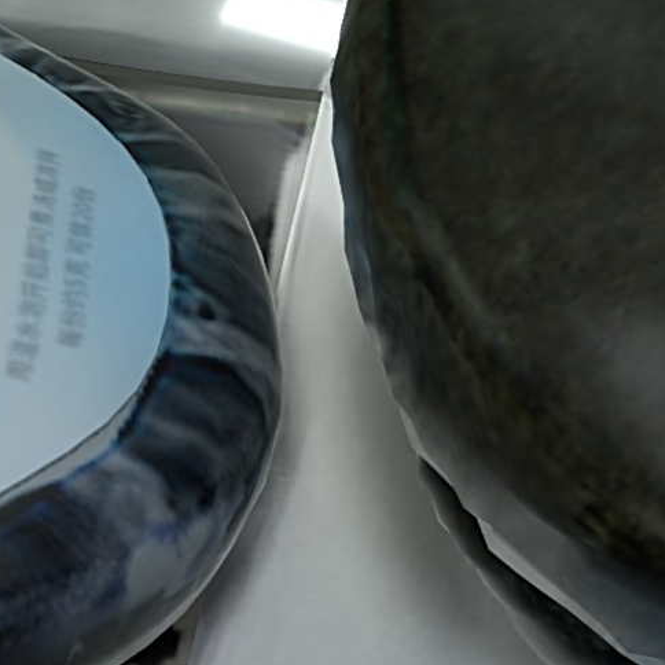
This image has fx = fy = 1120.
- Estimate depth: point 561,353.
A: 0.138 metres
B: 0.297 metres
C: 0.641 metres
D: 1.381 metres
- A
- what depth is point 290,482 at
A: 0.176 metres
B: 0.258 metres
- B
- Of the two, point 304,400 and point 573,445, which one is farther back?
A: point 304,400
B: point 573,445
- A
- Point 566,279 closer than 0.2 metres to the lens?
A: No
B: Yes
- B
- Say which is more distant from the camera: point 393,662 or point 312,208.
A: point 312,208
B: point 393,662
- A
